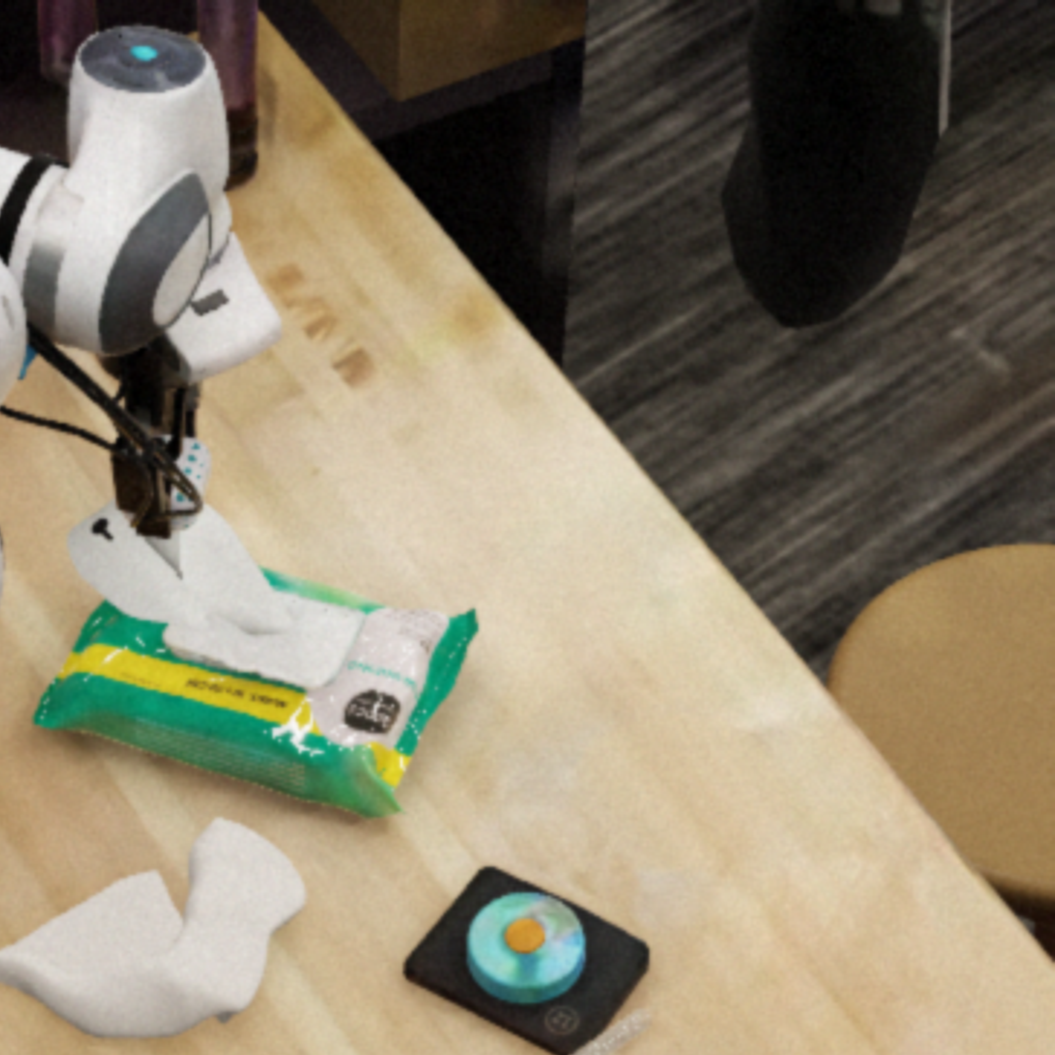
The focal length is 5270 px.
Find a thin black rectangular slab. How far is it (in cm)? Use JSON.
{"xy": [604, 972], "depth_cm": 307.3}
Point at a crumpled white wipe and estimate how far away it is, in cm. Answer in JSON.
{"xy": [207, 955], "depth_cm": 304.8}
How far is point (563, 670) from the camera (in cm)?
326.3
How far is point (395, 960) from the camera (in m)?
3.099
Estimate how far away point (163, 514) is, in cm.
304.6
